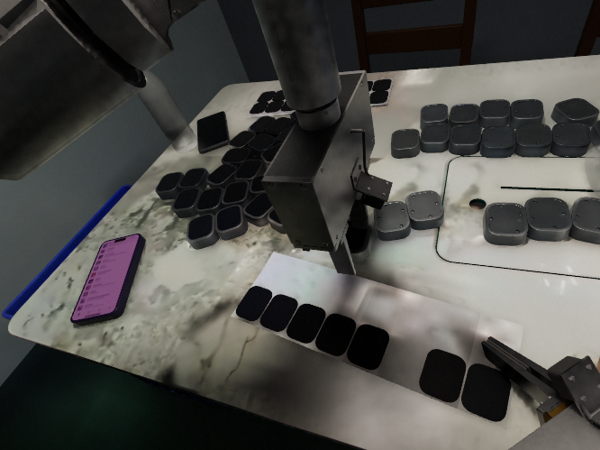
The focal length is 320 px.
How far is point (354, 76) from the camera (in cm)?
31.6
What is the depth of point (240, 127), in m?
0.788
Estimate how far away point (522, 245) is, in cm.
42.8
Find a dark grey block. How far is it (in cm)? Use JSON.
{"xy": [530, 135], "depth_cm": 52.4}
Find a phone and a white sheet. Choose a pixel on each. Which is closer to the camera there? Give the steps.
Phone: pixel (113, 289), depth ≈ 51.3 cm
White sheet: pixel (440, 326), depth ≈ 38.4 cm
Comparison: 38.4 < 51.3
Answer: white sheet
